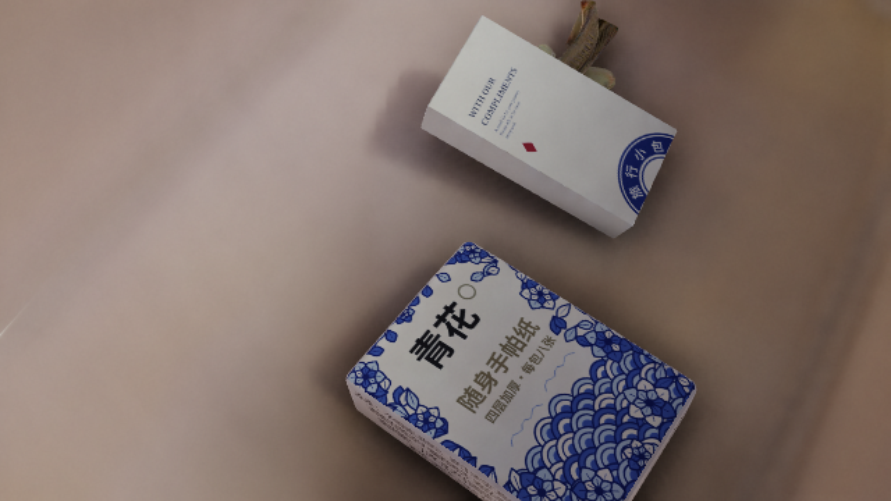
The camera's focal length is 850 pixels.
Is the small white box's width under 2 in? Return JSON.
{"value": true}
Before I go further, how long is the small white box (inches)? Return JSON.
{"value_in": 2.2}
